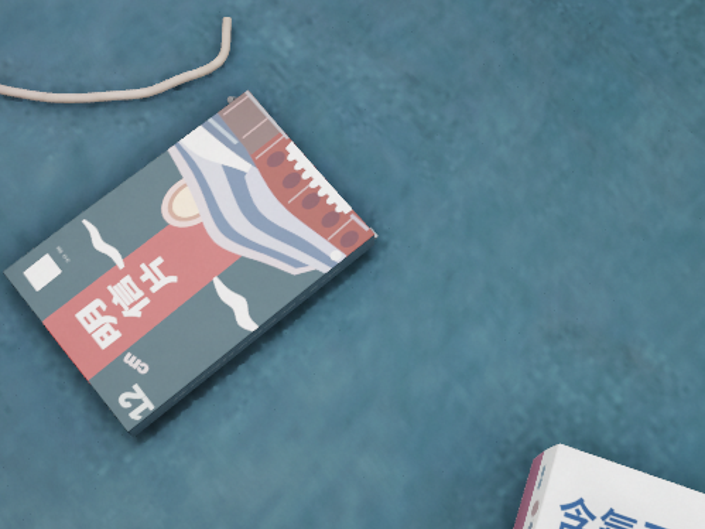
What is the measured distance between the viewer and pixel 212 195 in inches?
19.31

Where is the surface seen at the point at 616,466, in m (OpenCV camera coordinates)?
(0.111, 0.084, 0.441)

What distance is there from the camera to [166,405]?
46.6cm

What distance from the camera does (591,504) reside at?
435 millimetres

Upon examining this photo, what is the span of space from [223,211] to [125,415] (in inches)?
4.12

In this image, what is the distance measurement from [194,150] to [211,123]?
0.053ft

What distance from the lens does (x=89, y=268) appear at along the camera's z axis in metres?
0.476

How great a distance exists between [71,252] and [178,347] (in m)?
0.068

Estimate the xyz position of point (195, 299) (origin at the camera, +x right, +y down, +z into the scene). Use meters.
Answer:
(-0.072, 0.016, 0.475)

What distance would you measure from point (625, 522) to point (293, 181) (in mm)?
212

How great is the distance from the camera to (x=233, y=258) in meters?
0.482

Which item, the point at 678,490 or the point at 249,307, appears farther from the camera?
the point at 249,307

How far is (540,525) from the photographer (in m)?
0.431

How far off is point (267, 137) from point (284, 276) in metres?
0.070

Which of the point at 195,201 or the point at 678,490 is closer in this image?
the point at 678,490

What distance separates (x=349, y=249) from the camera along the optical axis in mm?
488

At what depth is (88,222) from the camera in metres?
0.482

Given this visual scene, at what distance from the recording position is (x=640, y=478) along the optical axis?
17.31 inches

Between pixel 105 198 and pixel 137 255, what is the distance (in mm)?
32

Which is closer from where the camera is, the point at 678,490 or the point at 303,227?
the point at 678,490

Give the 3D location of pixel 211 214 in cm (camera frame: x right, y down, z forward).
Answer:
(-6.7, -2.4, 48.8)
